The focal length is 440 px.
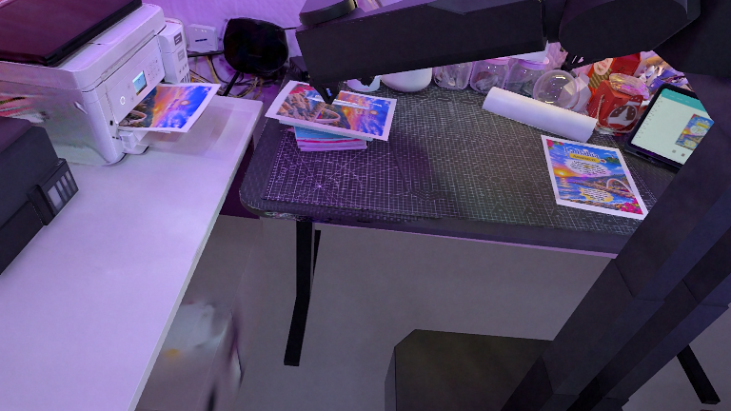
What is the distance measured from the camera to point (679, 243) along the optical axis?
1.760 feet

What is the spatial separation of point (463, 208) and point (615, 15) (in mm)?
527

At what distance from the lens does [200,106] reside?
1034mm

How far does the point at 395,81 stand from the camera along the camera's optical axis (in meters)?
1.273

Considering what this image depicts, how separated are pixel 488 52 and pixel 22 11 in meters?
0.963

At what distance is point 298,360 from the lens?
1.401m

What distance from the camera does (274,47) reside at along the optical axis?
1.370 metres

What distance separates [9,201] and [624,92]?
141.6 centimetres

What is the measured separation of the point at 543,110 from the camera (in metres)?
1.215

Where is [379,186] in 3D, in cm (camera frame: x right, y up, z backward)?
(3.0, 4.1, -96.1)

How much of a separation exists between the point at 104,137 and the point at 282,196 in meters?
0.387

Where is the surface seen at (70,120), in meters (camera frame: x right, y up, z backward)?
(-0.577, 0.167, -0.857)

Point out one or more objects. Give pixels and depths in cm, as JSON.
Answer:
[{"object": "black rounded panel", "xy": [245, 44], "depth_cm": 137.0}, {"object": "printed seaside sheet", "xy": [603, 180], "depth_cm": 106.8}, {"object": "white paper roll", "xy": [535, 115], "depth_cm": 122.0}, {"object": "black cutting mat", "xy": [470, 166], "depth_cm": 105.6}]

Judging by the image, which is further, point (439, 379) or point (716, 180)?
point (439, 379)

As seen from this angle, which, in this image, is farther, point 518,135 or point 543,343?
point 543,343

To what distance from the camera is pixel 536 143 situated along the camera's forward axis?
1.169 m

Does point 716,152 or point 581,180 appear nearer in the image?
point 716,152

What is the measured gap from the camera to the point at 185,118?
99.5cm
